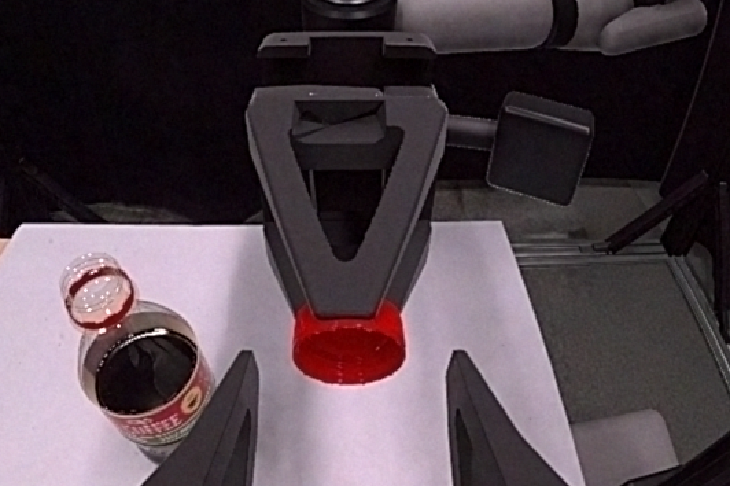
**Forward distance along the tool axis, fingertips to the red bottle cap seen at (x=350, y=348) in millimetres?**
9

**Check: the surface at (x=531, y=132) lies to the left of the end effector? Return a boolean.**
False

**fingertips to the surface at (x=526, y=327), forward component along the tool axis only in millimetres?**
127

**Measured only along the gripper's pointing direction, how far away from the fingertips is the surface at (x=445, y=258) in millimetres?**
201

**Left/right offset of the surface at (x=526, y=327) with respect to the end effector in millimetres? Positive means right.**
133

**Does the surface at (x=445, y=258) sit on the left-hand side of the gripper in this picture? Return a boolean.**
False

